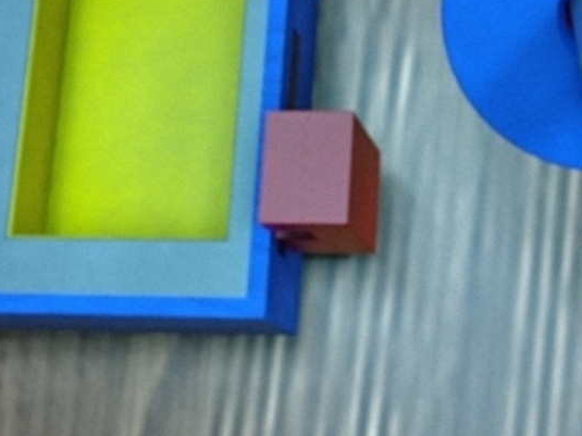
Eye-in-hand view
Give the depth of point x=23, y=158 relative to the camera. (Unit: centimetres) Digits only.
26.6
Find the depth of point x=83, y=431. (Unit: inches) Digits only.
10.8
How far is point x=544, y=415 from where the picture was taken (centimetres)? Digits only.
25.1
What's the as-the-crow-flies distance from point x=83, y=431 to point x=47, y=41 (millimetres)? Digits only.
84
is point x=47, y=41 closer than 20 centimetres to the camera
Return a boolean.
False
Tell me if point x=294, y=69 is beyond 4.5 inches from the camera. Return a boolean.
True
